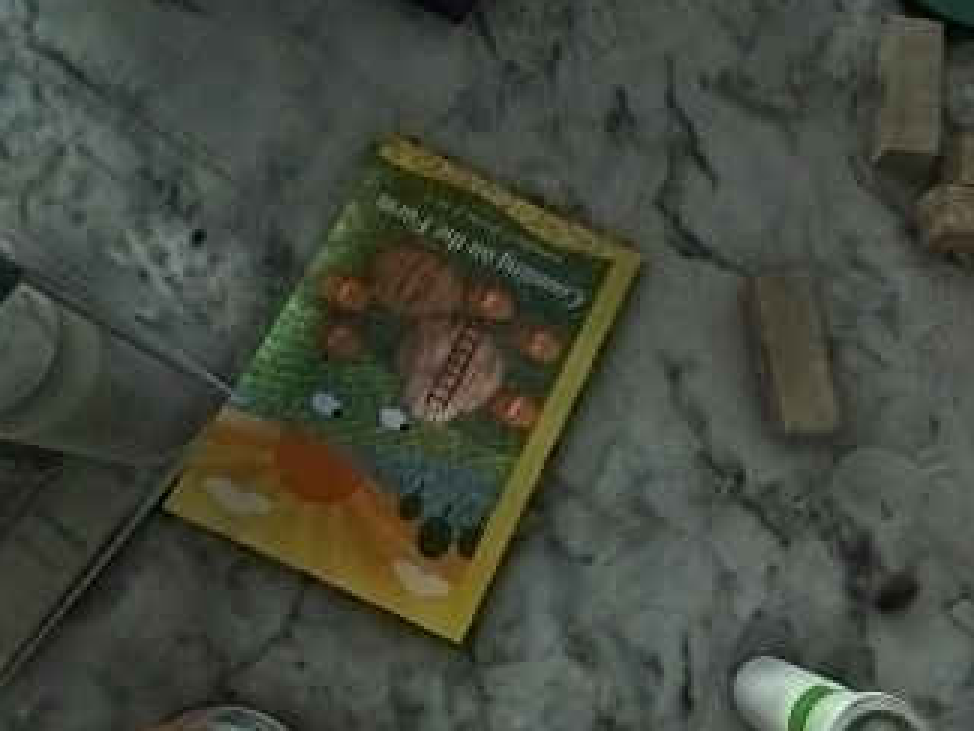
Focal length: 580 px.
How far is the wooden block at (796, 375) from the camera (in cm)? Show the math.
True size ≈ 7.6 cm
Edge pixels: (775, 270), (808, 436)
Apparent size = √((808 − 775)² + (436 − 270)²) = 169 px
Distance = focal length × true size ÷ apparent size = 580 × 7.6 ÷ 169 = 26.1 cm
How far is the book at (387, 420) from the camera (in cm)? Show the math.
True size ≈ 19.0 cm
Edge pixels: (312, 574), (500, 189)
Apparent size = √((500 − 312)² + (574 − 189)²) = 428 px
Distance = focal length × true size ÷ apparent size = 580 × 19.0 ÷ 428 = 25.7 cm
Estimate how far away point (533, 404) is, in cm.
25.7
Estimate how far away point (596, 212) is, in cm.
28.2
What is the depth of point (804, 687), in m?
0.195
